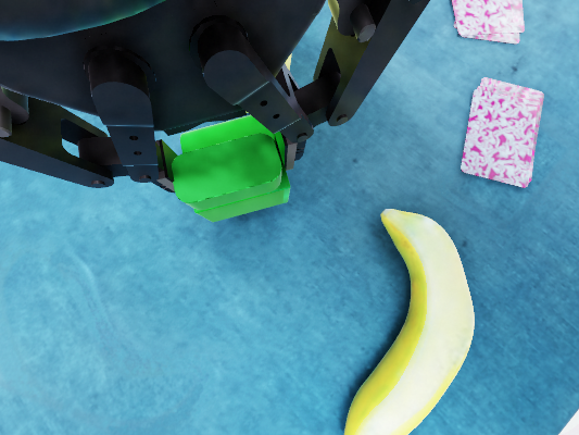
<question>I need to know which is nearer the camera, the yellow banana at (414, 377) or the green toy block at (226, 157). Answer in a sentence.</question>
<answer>Comparing the yellow banana at (414, 377) with the green toy block at (226, 157), the nearer to the camera is the green toy block.</answer>
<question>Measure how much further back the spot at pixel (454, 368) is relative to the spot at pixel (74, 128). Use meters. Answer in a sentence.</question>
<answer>The extra depth of the spot at pixel (454, 368) over the spot at pixel (74, 128) is 0.068 meters.</answer>
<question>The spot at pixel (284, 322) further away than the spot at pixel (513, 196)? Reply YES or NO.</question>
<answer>NO</answer>
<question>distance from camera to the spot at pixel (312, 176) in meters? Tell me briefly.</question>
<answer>The spot at pixel (312, 176) sits 0.205 meters from the camera.</answer>
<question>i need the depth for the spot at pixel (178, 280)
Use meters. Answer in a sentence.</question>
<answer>Relative to the camera, the spot at pixel (178, 280) sits at a depth of 0.181 meters.</answer>
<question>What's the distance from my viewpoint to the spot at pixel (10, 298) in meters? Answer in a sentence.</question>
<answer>The estimated depth of the spot at pixel (10, 298) from the camera is 0.168 meters.</answer>
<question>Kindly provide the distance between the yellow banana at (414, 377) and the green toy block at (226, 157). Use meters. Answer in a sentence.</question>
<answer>The distance from the yellow banana at (414, 377) to the green toy block at (226, 157) is 0.179 meters.</answer>
